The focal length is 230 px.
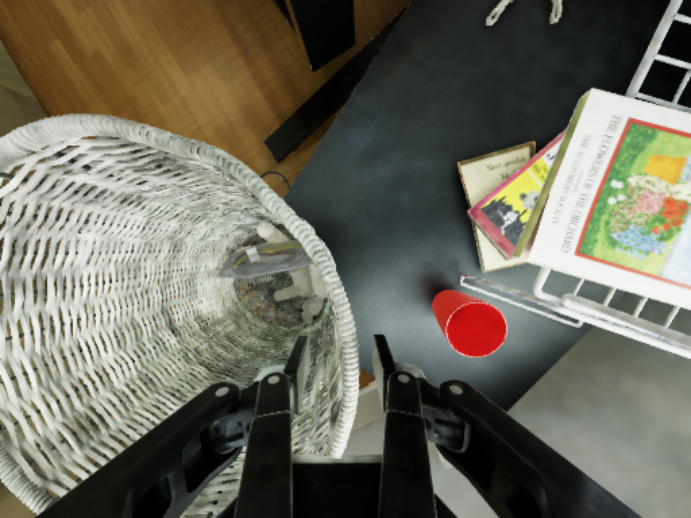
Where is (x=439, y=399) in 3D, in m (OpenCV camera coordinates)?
(0.036, 0.055, 0.088)

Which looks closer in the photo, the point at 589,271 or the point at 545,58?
the point at 589,271

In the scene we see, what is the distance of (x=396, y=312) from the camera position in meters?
0.403

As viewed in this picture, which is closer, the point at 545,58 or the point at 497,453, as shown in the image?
the point at 497,453

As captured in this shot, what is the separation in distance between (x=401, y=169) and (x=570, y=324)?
37.9 centimetres

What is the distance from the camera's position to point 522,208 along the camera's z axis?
334 millimetres

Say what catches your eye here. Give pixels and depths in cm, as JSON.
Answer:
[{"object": "red cup", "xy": [468, 332], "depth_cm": 34.6}, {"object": "grey translucent packet", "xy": [271, 258], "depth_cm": 32.4}, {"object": "cream book", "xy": [501, 166], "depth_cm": 34.3}, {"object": "white wire shelf", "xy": [566, 300], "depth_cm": 18.8}, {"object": "grey wicker basket", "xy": [119, 182], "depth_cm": 15.8}]

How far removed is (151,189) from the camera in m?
0.185

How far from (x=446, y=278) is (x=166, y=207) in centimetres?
39.7

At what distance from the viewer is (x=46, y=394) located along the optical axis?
0.631 feet

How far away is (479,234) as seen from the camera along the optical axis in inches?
14.10

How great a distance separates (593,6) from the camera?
0.322 meters

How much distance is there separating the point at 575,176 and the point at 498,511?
8.56 inches

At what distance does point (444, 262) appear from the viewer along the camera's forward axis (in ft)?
1.262

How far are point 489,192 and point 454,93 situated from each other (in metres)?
0.162

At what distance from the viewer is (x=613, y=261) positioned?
6.85 inches

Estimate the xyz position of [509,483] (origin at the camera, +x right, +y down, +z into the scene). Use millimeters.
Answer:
(48, 66, 66)

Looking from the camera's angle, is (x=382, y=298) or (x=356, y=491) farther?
(x=382, y=298)
